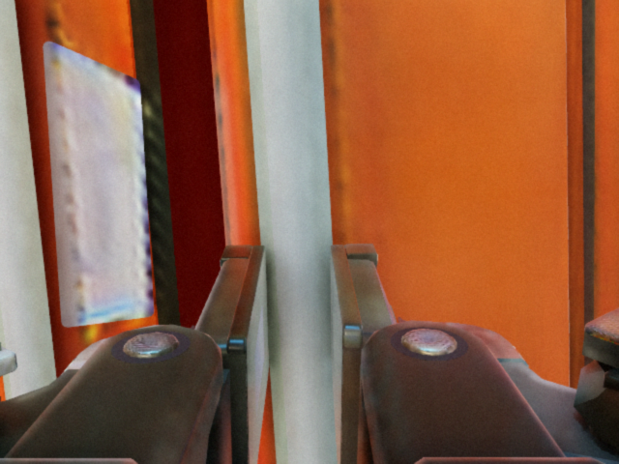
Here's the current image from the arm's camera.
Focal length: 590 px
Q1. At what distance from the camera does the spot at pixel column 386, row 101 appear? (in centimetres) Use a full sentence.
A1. From where the picture was taken, the spot at pixel column 386, row 101 is about 12.0 centimetres away.

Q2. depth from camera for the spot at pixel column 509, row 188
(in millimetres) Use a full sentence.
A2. The z-distance from the camera to the spot at pixel column 509, row 188 is 135 millimetres.

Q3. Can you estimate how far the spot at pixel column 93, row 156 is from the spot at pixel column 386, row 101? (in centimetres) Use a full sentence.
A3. Between the spot at pixel column 386, row 101 and the spot at pixel column 93, row 156, the distance is 7.5 centimetres.

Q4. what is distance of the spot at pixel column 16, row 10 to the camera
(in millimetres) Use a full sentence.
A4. The distance between the lens and the spot at pixel column 16, row 10 is 138 millimetres.

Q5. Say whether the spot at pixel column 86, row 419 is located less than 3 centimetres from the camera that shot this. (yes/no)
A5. No

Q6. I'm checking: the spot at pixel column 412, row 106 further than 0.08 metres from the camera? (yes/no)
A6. Yes

